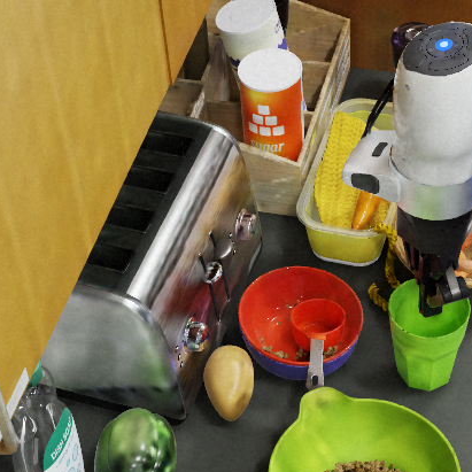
Along the camera's viewing axis, the red measuring scoop at column 307, row 317 is 5 feet out.
The tan egg-shaped food at column 232, row 380 is at a depth of 5 feet.
The image puts the dish soap bottle at column 43, row 466 at a depth of 4 feet.
